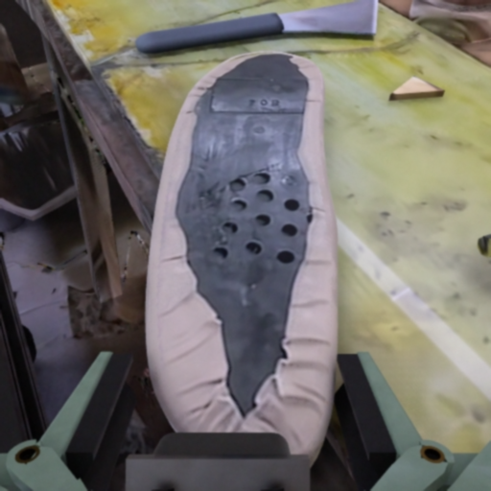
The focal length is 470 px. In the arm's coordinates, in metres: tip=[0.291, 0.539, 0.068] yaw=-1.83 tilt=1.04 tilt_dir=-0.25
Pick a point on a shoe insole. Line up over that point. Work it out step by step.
Shoe insole: pixel (204, 295)
Going straight down, the gripper lands at: (235, 360)
Offset right in the picture ≈ -0.012 m
Offset up in the picture ≈ 0.019 m
Picture right, in the arm's axes = (cos(yaw), sin(yaw)) = (cos(-1.83), sin(-1.83)) = (-0.256, -0.967)
Picture up, in the arm's axes = (-sin(yaw), cos(yaw)) = (0.967, -0.256)
Move = offset right × picture right + offset up × picture up = -0.012 × (-0.256, -0.967) + 0.019 × (0.967, -0.256) = (0.021, 0.007) m
New position = tip + move = (0.291, 0.539) + (0.021, 0.007) = (0.312, 0.546) m
Length of the move = √(0.021² + 0.007²) = 0.022 m
Already lined up (within 0.02 m)? 0.022 ≥ 0.02, so no
